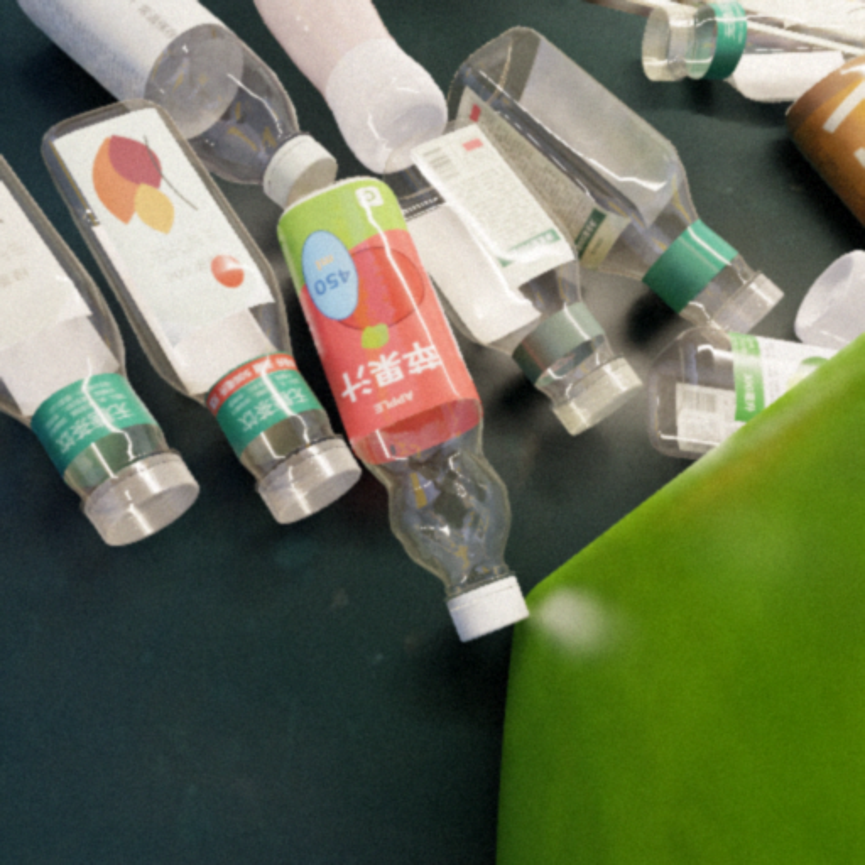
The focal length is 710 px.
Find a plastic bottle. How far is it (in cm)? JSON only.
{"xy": [460, 505], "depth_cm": 27.7}
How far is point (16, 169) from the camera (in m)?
0.361
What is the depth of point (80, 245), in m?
0.352
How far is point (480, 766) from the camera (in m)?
0.297
